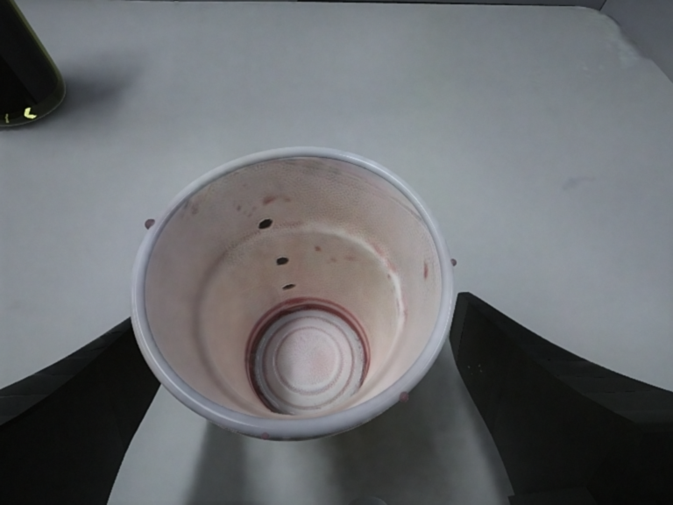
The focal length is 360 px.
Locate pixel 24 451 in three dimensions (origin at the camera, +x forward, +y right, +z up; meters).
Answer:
(0.061, -0.052, -0.033)

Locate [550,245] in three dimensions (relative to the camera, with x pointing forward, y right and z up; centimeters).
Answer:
(19.8, 11.7, 0.4)

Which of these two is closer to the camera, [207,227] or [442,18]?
[207,227]

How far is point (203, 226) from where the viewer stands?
10.0 centimetres

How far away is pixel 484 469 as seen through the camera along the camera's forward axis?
141 millimetres

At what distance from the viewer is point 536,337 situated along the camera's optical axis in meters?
0.092

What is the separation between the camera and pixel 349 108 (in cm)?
25.4

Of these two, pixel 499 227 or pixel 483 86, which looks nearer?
pixel 499 227

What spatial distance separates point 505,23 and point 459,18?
0.133ft

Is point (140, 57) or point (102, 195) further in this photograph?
point (140, 57)

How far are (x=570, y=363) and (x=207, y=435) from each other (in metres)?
0.130

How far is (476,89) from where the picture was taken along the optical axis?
270 mm

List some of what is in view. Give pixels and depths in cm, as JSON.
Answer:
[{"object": "cup", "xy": [312, 282], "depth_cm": 14.7}]

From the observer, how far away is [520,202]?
21.4 centimetres

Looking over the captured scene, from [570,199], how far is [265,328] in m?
0.191

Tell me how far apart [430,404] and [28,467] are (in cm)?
13.2

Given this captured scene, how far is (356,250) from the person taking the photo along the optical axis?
0.123m

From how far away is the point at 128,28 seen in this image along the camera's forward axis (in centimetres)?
29.8
